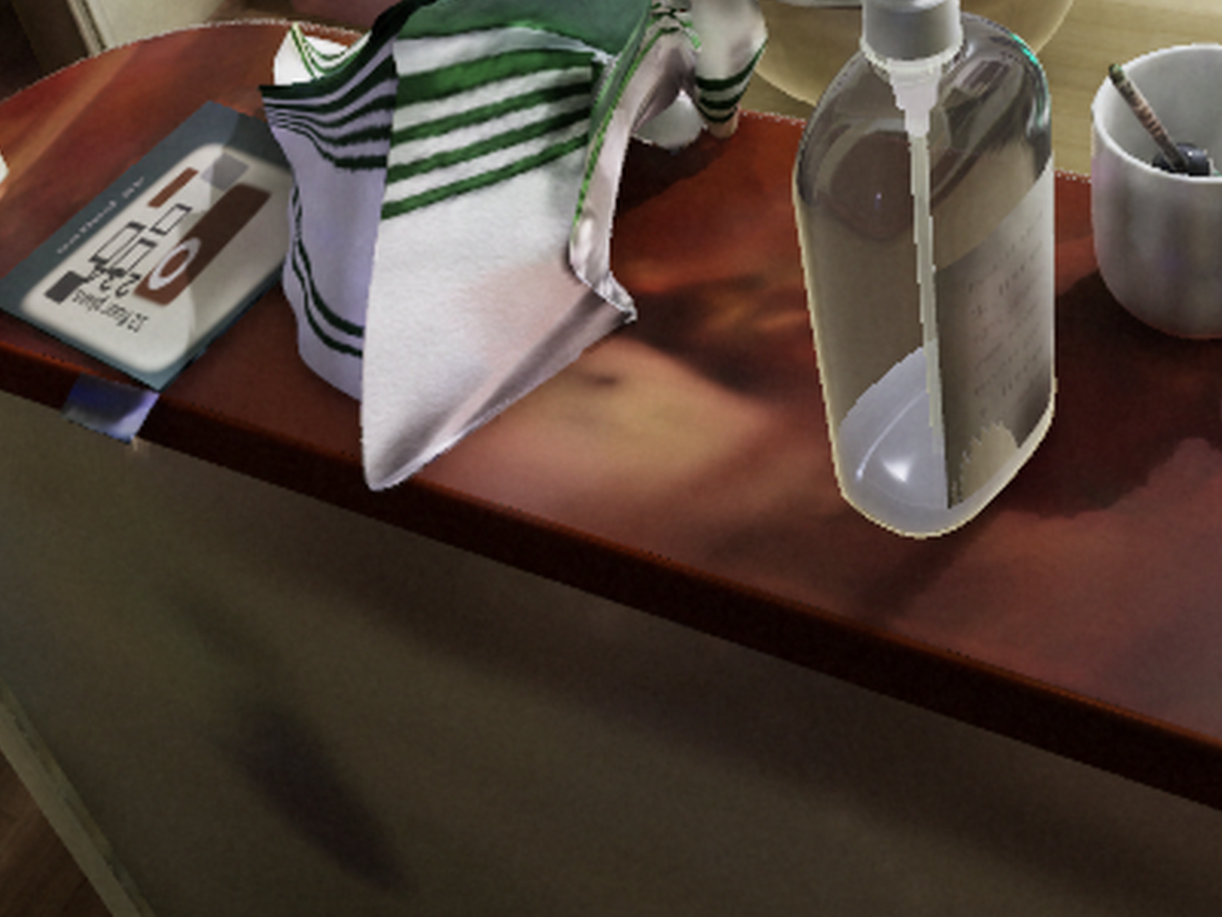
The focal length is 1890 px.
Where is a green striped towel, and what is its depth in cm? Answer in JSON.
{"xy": [391, 166], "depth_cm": 75.5}
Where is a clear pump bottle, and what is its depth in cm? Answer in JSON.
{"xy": [937, 230], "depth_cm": 61.2}
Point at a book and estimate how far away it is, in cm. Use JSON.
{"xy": [163, 287], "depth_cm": 91.2}
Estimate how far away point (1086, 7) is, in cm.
117.3
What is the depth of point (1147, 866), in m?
0.819
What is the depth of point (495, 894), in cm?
124.3
